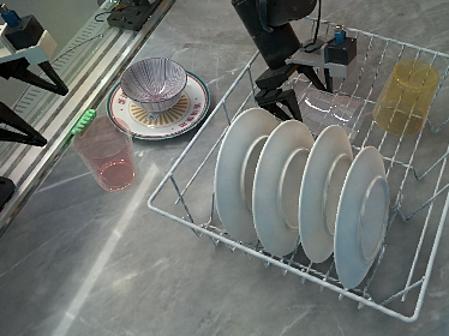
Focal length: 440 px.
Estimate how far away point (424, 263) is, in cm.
61.6
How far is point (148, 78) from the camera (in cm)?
78.3
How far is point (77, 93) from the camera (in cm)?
82.1
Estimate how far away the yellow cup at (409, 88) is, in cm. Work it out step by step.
Actual size ≈ 11.6 cm
Edges: (392, 134), (421, 61)
Size in pixels = √((421 − 392)² + (134 − 61)²) = 79 px
Depth = focal length × actual size ÷ size in pixels = 440 × 11.6 ÷ 79 = 64.6 cm
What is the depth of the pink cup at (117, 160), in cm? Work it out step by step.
Actual size ≈ 11.3 cm
Edges: (90, 120), (132, 183)
Size in pixels = √((132 − 90)² + (183 − 120)²) = 76 px
Depth = focal length × actual size ÷ size in pixels = 440 × 11.3 ÷ 76 = 65.4 cm
